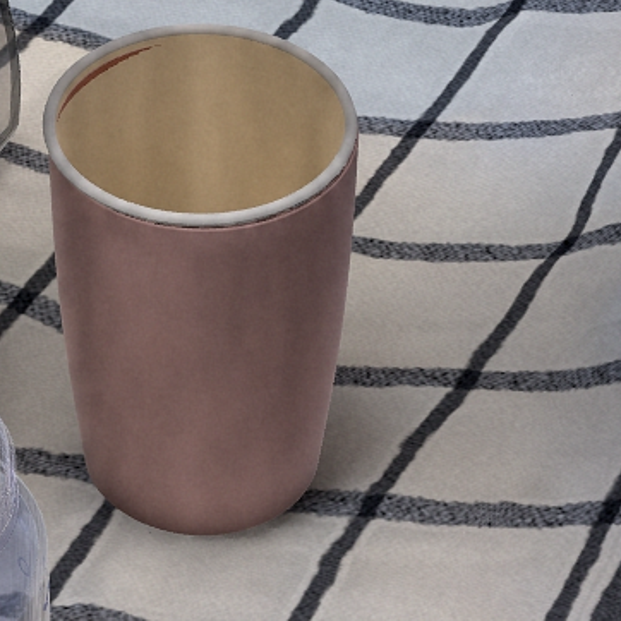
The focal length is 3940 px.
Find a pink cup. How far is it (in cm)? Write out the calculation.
Location: (227, 403)
Opposite edges: (65, 350), (343, 324)
Apparent size = √((343 - 65)² + (350 - 324)²) = 279 px
Actual size ≈ 6.7 cm
Depth = focal length · actual size / apparent size = 3940 · 6.7 / 279 = 94.6 cm
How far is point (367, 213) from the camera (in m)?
1.061
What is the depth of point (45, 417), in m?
1.000
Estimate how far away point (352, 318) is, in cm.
103.2
